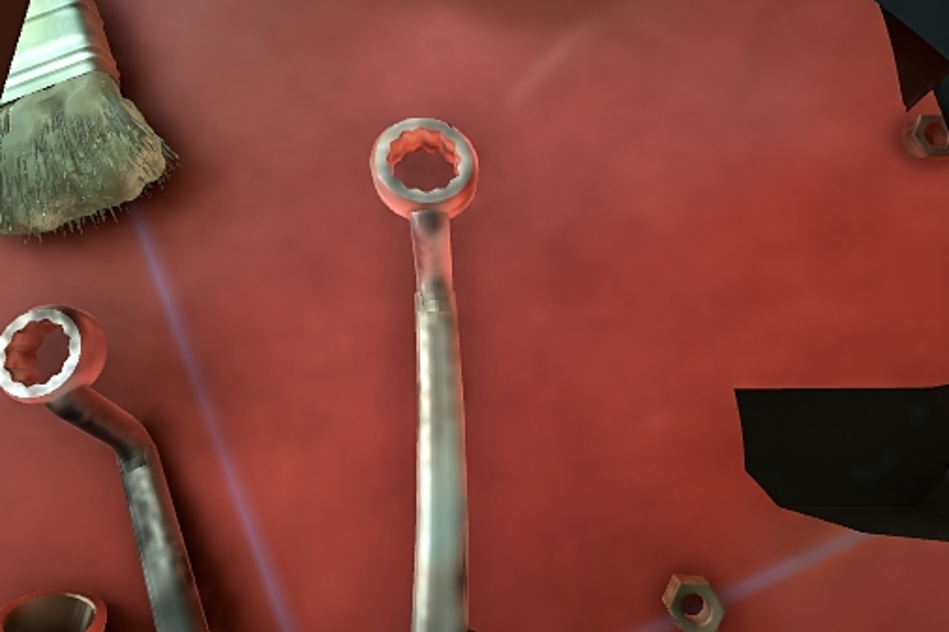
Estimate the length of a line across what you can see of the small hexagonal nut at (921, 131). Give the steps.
Real size ≈ 1.1 cm
Opposite edges: (916, 116), (933, 161)
Apparent size = √((933 - 916)² + (161 - 116)²) = 48 px
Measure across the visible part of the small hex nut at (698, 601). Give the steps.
Real size ≈ 1.0 cm
Opposite edges: (673, 617), (714, 593)
Apparent size = √((714 - 673)² + (617 - 593)²) = 48 px
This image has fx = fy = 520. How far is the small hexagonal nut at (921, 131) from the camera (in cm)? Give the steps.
Depth = focal length × real size / apparent size = 520 × 1.1 / 48 = 11.9 cm
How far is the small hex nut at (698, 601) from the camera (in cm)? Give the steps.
Depth = focal length × real size / apparent size = 520 × 1.0 / 48 = 10.8 cm
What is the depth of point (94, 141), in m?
0.12
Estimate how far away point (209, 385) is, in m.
0.12
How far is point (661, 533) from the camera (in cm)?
11.6
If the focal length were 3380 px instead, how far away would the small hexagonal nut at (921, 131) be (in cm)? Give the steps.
Depth = focal length × real size / apparent size = 3380 × 1.1 / 48 = 77.5 cm
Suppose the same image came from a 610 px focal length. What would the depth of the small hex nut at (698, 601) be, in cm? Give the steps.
Depth = focal length × real size / apparent size = 610 × 1.0 / 48 = 12.7 cm
